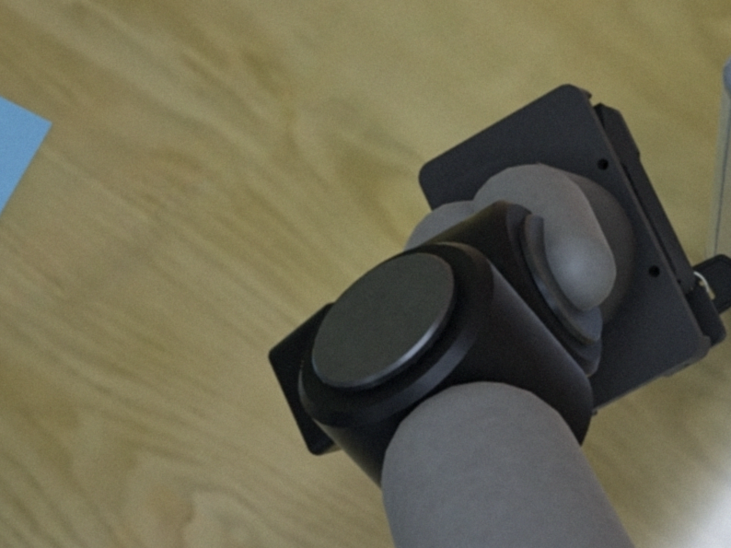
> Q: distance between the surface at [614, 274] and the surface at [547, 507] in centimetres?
15.0
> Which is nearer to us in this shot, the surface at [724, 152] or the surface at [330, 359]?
surface at [330, 359]
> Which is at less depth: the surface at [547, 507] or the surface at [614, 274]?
surface at [547, 507]
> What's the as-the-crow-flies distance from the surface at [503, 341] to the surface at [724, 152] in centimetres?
29.9
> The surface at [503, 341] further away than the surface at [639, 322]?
No.
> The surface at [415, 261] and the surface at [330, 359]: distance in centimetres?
3.6
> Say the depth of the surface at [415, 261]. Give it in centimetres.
71.5
